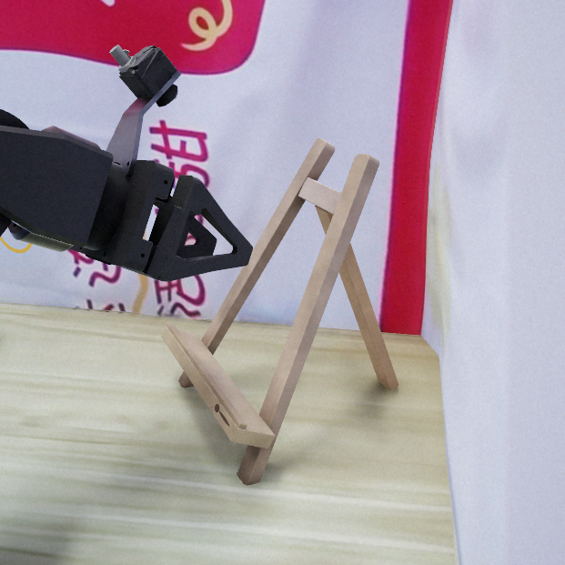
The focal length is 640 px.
1. The light wooden easel stand at (294, 355) is further than the spot at (136, 268) by how much? Answer in m.
Roughly 0.109 metres
2. The spot at (354, 279) is further than the spot at (58, 131) by how much? Answer in m.
Roughly 0.187 metres
3. Distance of the spot at (297, 206) from camera < 0.4 metres?
No
4. Taking the spot at (112, 205) as the closer one, how much farther is the spot at (245, 475)? Answer in m.
Roughly 0.107 metres
5. Distance of the spot at (136, 268) relative to the spot at (297, 206)? Answer in m.
Roughly 0.213 metres
6. Estimate the camera's range to the spot at (295, 358). Answer in m.
Roughly 0.486 metres
7. Kindly provide the distance between the light wooden easel stand at (294, 355) and the spot at (58, 131). Answer in m.
Roughly 0.229 metres
